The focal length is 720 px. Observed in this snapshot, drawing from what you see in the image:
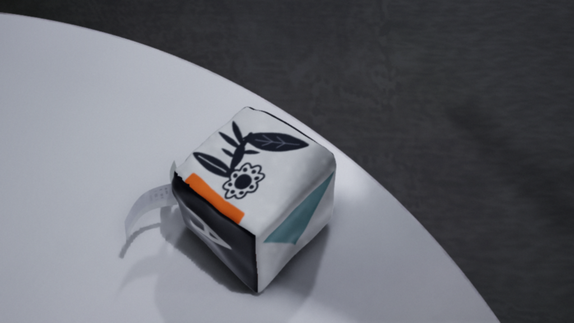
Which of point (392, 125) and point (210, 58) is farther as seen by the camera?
point (210, 58)

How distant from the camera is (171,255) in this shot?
0.491 m

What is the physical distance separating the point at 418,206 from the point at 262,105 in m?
0.888

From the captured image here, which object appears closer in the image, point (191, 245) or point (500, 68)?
point (191, 245)

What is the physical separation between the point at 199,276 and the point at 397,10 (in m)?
1.368

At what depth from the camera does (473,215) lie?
139.7 cm

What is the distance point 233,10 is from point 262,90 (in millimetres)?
265

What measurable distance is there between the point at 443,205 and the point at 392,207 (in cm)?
91.7

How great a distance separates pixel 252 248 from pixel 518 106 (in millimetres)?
1266

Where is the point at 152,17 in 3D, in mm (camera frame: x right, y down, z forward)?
(-319, -342, 1698)

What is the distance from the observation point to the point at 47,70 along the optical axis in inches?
22.90

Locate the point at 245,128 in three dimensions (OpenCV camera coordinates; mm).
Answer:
(-27, -21, 460)

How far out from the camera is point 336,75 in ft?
5.265

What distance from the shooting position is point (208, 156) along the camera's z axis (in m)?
0.447

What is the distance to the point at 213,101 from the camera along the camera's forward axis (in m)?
0.572

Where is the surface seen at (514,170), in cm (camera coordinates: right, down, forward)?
(46.4, 1.9, 146.4)

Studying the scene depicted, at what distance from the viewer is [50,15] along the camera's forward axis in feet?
5.545

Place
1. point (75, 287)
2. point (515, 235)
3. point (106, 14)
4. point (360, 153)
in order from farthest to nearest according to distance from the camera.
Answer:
point (106, 14), point (360, 153), point (515, 235), point (75, 287)

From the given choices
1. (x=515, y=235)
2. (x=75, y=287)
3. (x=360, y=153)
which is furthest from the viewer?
(x=360, y=153)

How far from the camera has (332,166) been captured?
1.474ft

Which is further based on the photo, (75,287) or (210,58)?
(210,58)

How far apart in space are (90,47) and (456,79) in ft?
3.770
